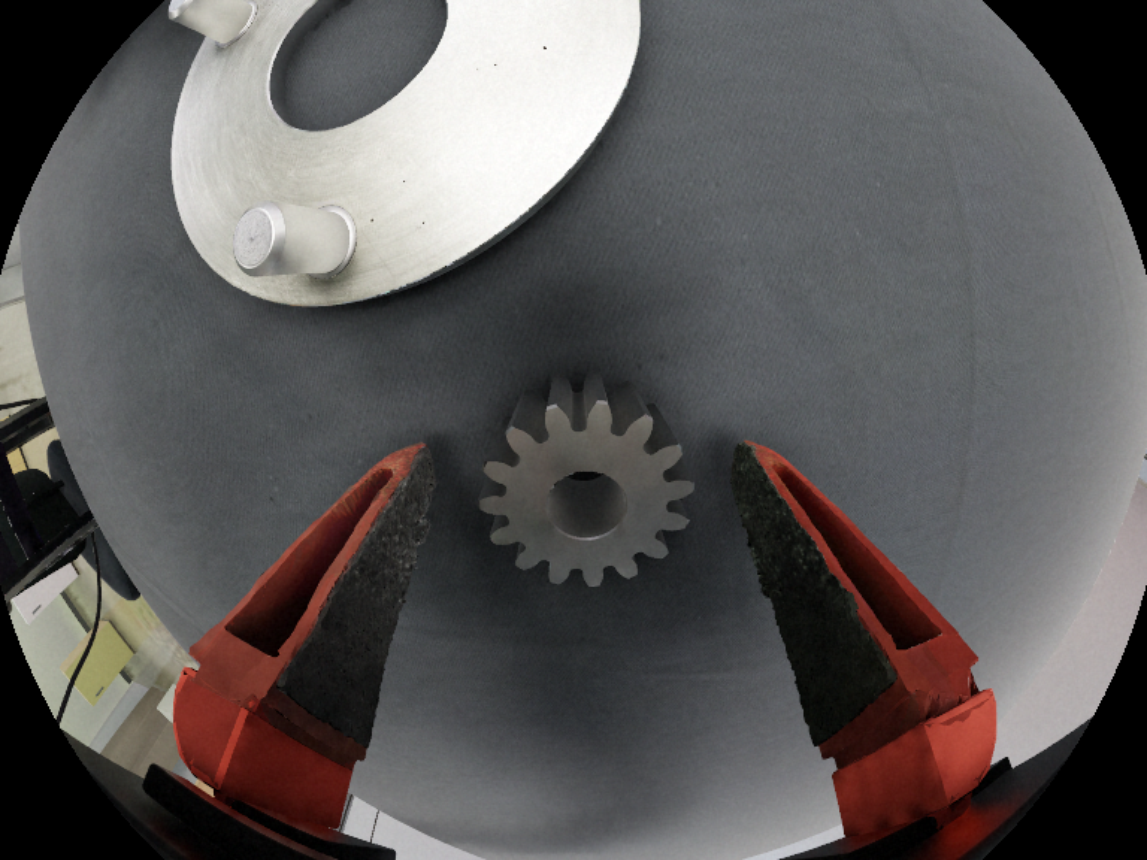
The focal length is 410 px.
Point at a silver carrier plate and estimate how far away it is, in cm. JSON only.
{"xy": [465, 150], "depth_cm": 6.9}
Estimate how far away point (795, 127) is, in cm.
7.1
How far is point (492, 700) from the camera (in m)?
0.142
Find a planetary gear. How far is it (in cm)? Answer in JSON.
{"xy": [556, 426], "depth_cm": 7.2}
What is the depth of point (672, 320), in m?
0.090
